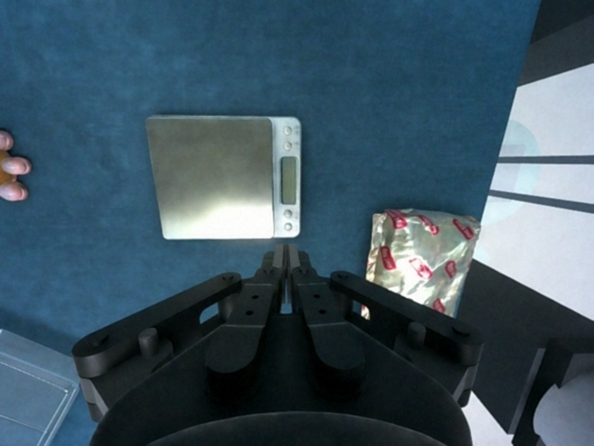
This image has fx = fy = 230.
- What's the depth of the spot at 152,193 in this frame, in mm? Return JSON.
- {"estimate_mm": 210}
- Report the depth value at the kitchen scale @ 250,176. Measure in mm. Return JSON.
- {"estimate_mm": 193}
- Pick the farther one: the spot at 102,399 or the spot at 318,177. Return JSON.
- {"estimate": "spot at 318,177"}
- If I'm looking through this camera, how far away is the spot at 130,152, in mm? Return JSON.
- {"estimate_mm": 201}
- Along the viewing direction, how far away is the spot at 87,124, in mm? Return JSON.
- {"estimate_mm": 194}
